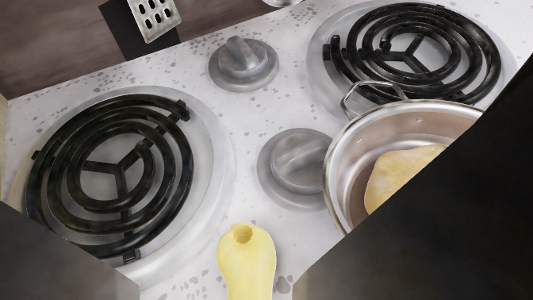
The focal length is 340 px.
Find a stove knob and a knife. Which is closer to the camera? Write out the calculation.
Stove knob: pixel (253, 55), depth ~ 23.6 cm
Knife: pixel (256, 263), depth ~ 15.2 cm
Comparison: 15.2 < 23.6
Closer to the camera: knife
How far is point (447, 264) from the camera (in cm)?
2.4
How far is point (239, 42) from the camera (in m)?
0.242
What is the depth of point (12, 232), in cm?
3.4
